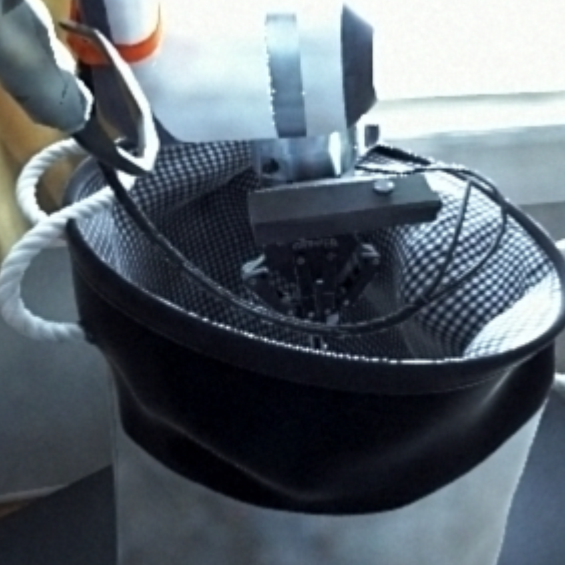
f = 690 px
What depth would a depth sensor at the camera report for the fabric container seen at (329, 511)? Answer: 43.6 cm
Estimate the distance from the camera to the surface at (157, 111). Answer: 43.4 cm
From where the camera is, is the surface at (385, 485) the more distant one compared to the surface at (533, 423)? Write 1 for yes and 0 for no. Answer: 0
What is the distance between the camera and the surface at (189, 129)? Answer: 44.7 cm
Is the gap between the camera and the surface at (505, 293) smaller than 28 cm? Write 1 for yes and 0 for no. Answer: 0
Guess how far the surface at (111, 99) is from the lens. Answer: 42.8 cm
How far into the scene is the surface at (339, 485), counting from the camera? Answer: 41.8 cm
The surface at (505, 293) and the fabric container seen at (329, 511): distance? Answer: 22.1 cm
